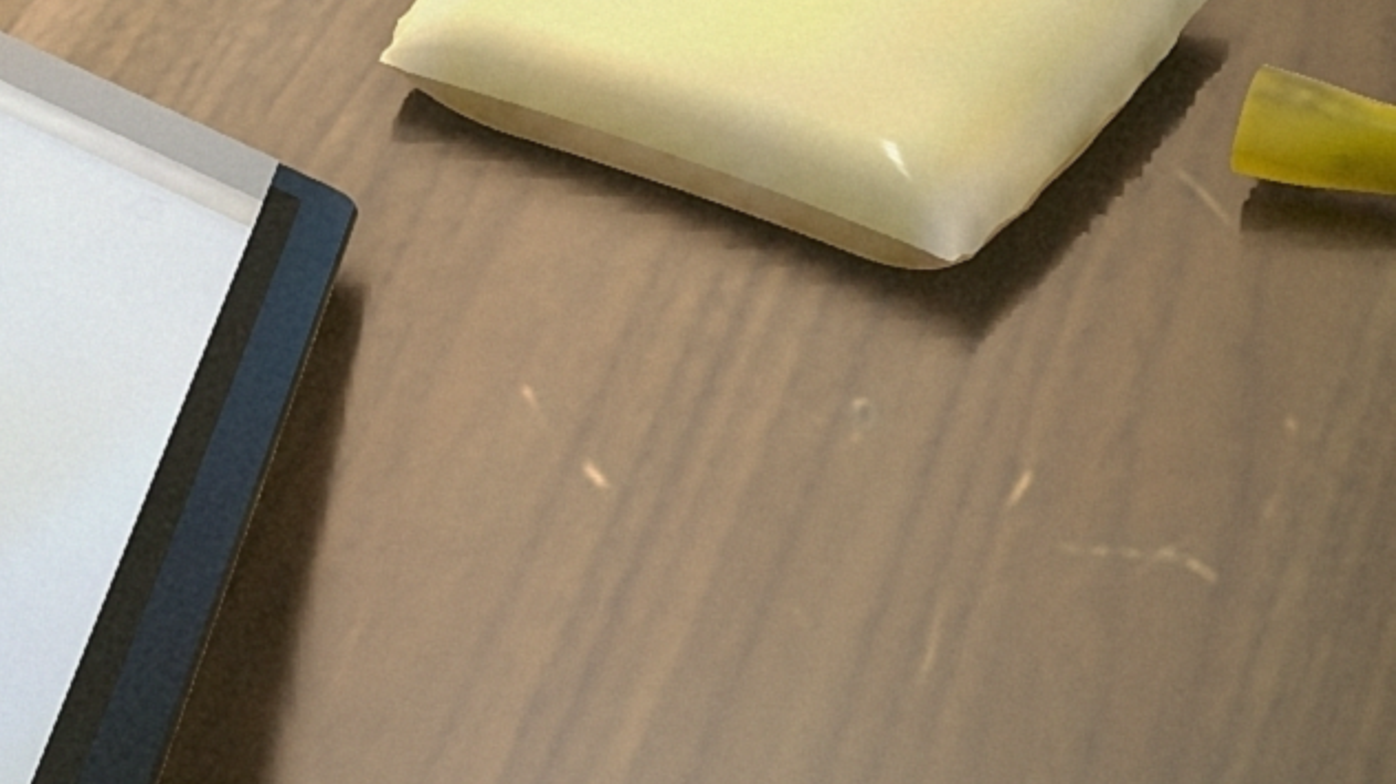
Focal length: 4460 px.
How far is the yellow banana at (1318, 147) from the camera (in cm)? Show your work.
Physical size ≈ 1.3 cm
Endpoints: (1310, 185), (1332, 86)
Size in pixels = sqrt((1332 - 1310)^2 + (185 - 86)^2) = 101 px
Distance = focal length * physical size / size in pixels = 4460 * 1.3 / 101 = 57.4 cm
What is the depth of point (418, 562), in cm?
55.8
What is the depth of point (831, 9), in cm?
61.1
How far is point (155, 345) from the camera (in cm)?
54.9
